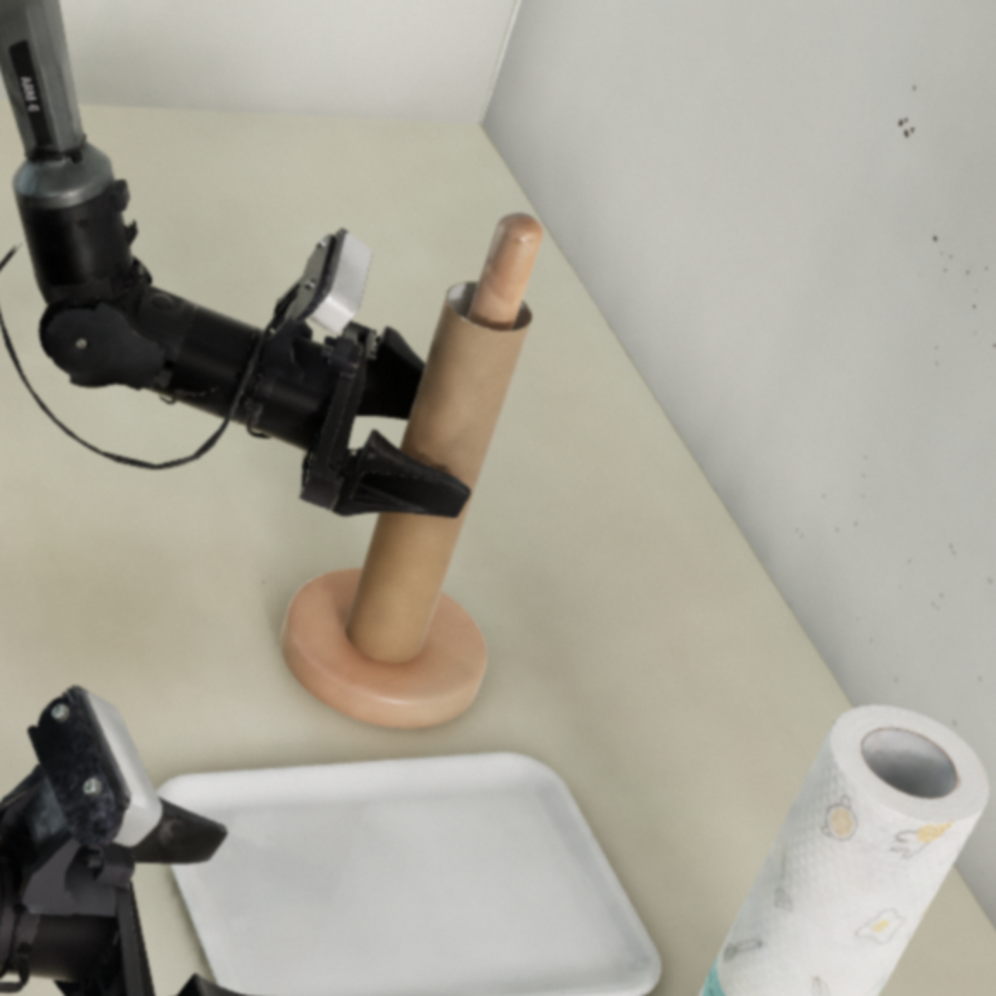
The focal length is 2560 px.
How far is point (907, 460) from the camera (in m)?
1.60
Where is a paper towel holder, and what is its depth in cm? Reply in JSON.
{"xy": [363, 698], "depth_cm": 154.9}
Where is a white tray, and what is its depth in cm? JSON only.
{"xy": [463, 907], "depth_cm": 145.0}
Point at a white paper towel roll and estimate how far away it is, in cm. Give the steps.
Pixel: (869, 786)
Edges: (751, 888), (897, 961)
Span in pixels = sqrt((897 - 751)^2 + (961 - 888)^2) = 163 px
Physical span: about 8.0 cm
Depth = focal length * physical span / span in pixels = 2560 * 8.0 / 163 = 125.6 cm
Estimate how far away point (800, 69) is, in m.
1.71
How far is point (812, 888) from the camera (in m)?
1.25
